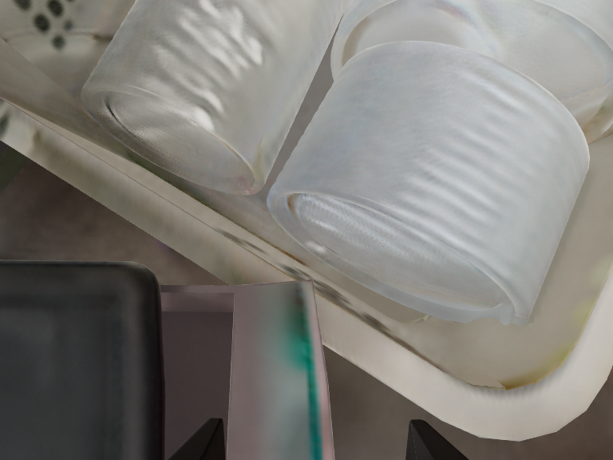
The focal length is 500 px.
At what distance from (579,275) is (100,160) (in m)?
0.19

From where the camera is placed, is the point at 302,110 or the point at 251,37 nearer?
the point at 251,37

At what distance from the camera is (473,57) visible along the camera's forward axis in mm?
185

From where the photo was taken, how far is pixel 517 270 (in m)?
0.18

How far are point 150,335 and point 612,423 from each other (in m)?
0.27

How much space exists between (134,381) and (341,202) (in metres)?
0.10

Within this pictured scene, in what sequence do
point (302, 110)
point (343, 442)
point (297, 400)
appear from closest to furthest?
1. point (297, 400)
2. point (343, 442)
3. point (302, 110)

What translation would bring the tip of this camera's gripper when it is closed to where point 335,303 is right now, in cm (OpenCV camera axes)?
(0.9, -1.8, 7.5)

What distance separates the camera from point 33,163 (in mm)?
311

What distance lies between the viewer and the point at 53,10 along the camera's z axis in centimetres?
24.3

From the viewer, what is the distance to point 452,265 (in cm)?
19.5

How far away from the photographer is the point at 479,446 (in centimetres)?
26.9

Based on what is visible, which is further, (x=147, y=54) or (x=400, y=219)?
(x=147, y=54)

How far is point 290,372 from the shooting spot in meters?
0.13

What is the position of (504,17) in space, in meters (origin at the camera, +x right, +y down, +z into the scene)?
(0.078, -0.084, 0.196)

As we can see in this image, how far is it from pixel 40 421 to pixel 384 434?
7.68 inches

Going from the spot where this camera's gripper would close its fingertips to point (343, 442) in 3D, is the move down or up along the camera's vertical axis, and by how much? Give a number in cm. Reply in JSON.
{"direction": "down", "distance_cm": 7.0}

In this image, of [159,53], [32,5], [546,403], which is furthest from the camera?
[32,5]

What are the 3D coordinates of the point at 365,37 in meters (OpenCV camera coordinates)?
(0.027, -0.090, 0.232)

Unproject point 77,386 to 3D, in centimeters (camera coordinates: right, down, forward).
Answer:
(-5.6, 3.9, 12.2)

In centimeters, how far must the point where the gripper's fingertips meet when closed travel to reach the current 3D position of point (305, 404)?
2.4

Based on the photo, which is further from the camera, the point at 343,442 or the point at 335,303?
the point at 343,442

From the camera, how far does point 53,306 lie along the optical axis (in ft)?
0.42

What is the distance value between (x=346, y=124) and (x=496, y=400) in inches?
4.43

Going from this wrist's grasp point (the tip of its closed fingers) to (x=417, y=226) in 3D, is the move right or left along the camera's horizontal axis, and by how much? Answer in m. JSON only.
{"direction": "right", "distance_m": 0.035}

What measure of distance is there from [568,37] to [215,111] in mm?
145

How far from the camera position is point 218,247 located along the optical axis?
182 mm
